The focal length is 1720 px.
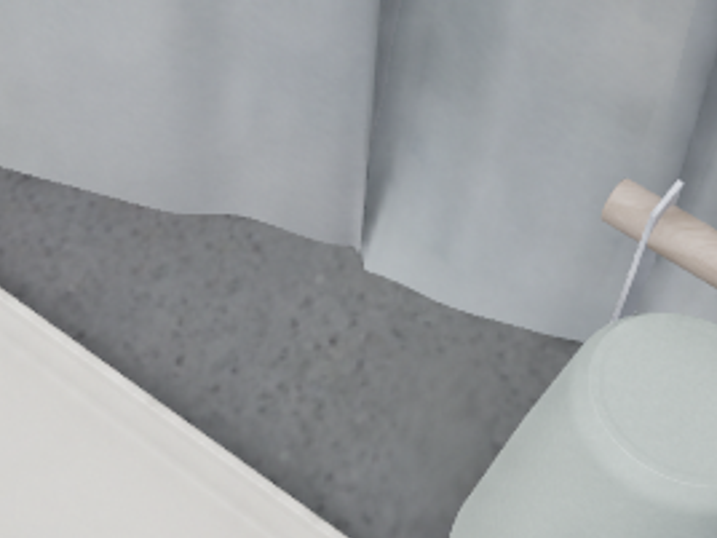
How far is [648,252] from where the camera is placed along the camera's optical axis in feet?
1.583

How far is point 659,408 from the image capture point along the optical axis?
17.91 inches

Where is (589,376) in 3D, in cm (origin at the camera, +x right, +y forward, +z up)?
(5.9, 45.7, -2.7)

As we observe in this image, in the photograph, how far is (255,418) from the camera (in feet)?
2.010

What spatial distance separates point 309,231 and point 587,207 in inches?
4.26

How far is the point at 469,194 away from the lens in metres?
0.628

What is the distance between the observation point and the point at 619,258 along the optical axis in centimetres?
62.3

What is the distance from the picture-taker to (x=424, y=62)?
24.12 inches

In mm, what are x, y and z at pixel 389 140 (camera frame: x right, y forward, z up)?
(11, 638, 47)

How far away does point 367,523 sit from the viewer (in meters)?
0.594

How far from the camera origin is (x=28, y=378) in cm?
60.6

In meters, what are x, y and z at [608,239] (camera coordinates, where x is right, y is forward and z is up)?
(0.088, 0.619, 0.011)

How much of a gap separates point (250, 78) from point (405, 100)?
0.061 meters

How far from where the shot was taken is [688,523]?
448mm
